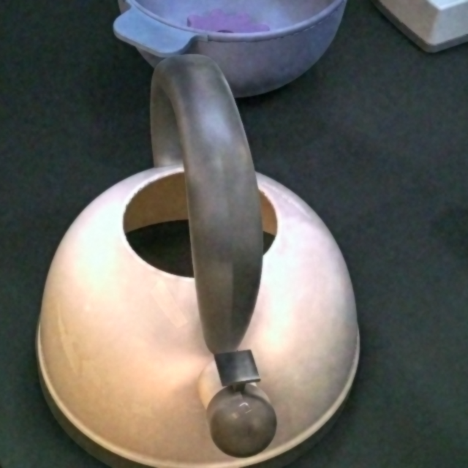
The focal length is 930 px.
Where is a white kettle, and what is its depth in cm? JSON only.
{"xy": [229, 277], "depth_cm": 26.3}
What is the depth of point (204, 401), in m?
0.29
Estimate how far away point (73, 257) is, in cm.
31.8
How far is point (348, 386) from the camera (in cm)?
33.9
